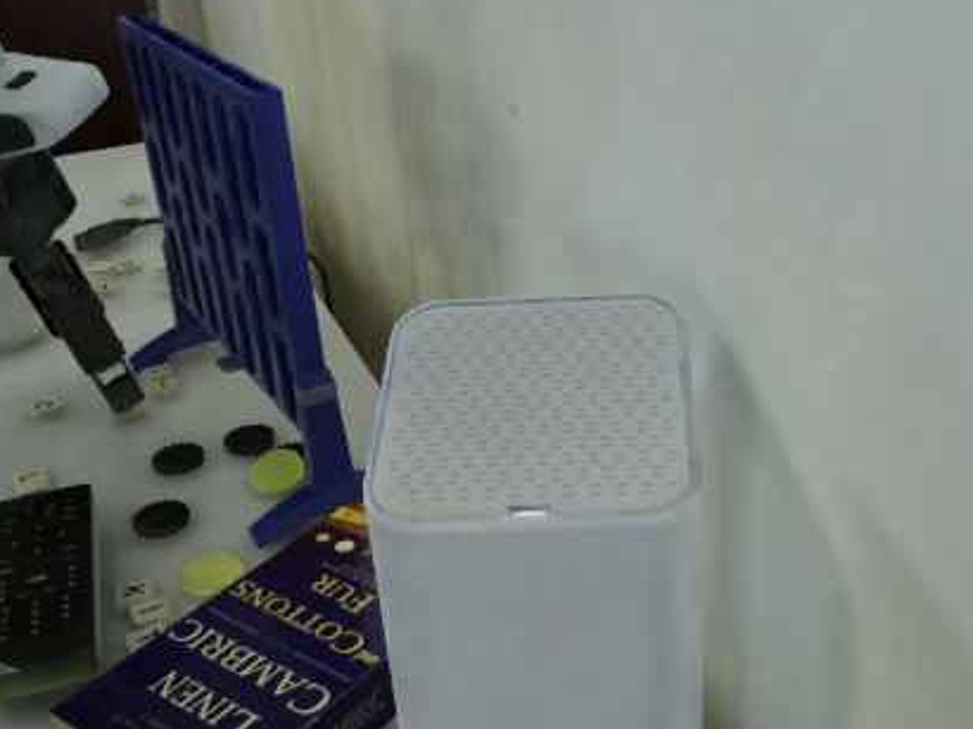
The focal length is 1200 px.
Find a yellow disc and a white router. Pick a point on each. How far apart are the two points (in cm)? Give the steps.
Yellow disc: pixel (212, 580), depth ≈ 63.9 cm
White router: pixel (587, 706), depth ≈ 38.2 cm
Difference in the image plane ≈ 19.0 cm
Depth difference = 63.9 - 38.2 = 25.7 cm
Total distance = √(difference in the image plane² + depth difference²) = √(19.0² + 25.7²) = 32.0 cm
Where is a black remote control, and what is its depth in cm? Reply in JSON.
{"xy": [58, 575], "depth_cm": 61.4}
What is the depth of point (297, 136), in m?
1.385
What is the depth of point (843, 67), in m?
0.332
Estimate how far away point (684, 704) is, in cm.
38.5
